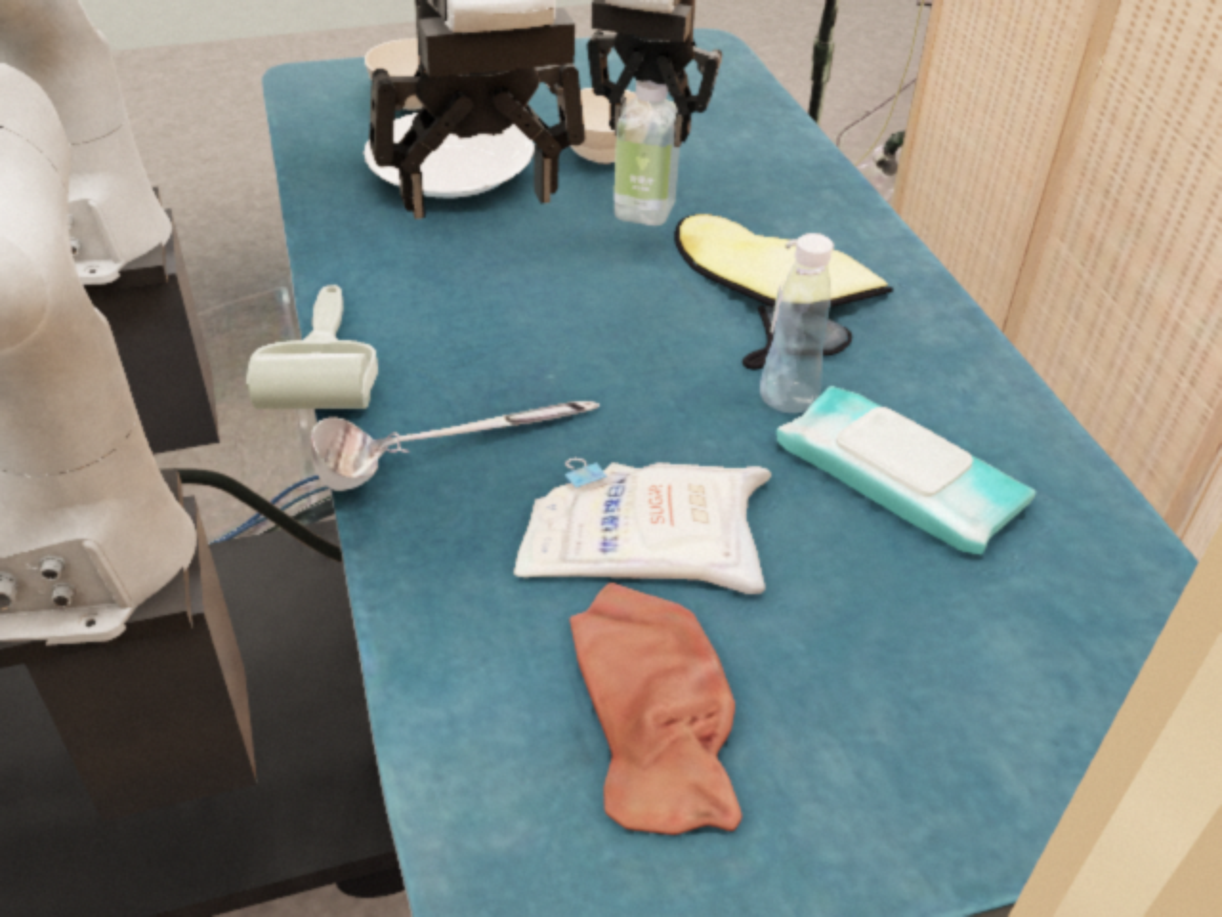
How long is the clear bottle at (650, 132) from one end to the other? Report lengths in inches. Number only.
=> 5.3
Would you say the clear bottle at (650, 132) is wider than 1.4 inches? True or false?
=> True
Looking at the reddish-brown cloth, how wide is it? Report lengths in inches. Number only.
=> 4.0
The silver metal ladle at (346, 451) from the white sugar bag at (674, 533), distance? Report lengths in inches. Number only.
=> 12.3
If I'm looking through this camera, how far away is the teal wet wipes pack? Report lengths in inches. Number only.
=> 41.4
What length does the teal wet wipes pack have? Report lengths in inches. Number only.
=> 8.2
